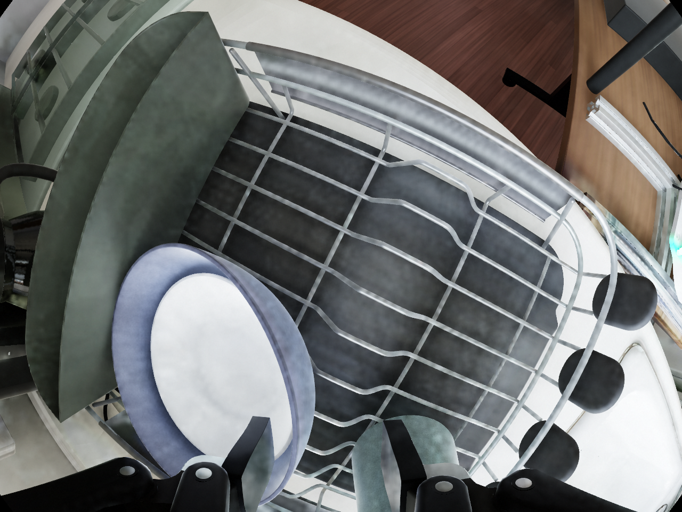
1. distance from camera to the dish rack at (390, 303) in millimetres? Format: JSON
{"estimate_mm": 172}
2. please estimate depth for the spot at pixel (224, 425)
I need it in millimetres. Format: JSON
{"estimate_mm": 181}
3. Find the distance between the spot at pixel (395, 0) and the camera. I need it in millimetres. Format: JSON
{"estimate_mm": 1193}
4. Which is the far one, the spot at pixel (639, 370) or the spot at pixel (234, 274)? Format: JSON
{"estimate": "spot at pixel (639, 370)"}
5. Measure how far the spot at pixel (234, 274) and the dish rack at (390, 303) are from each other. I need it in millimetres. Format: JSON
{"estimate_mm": 94}
